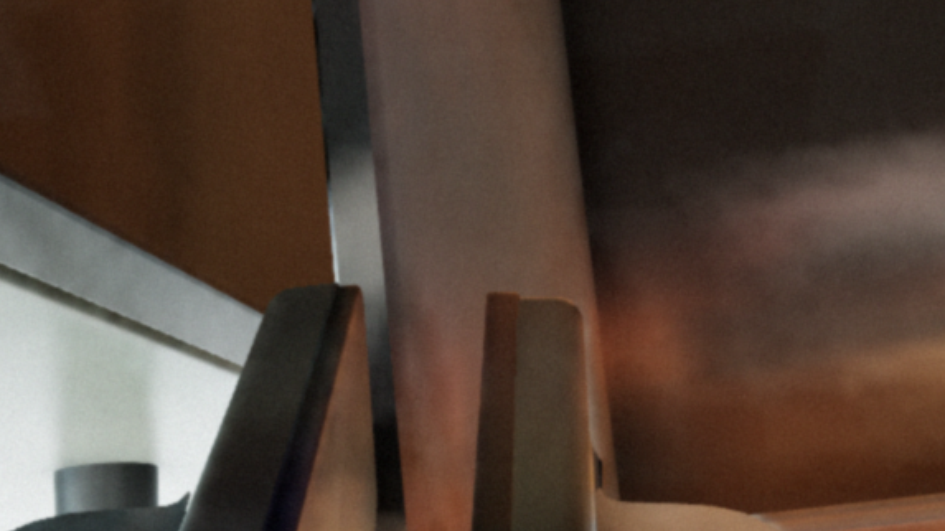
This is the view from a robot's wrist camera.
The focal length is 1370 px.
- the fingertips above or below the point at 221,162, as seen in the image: below
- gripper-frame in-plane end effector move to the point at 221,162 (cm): left: 2.0 and up: 1.5
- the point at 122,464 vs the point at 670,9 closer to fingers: point at 122,464
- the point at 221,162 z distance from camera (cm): 12.3
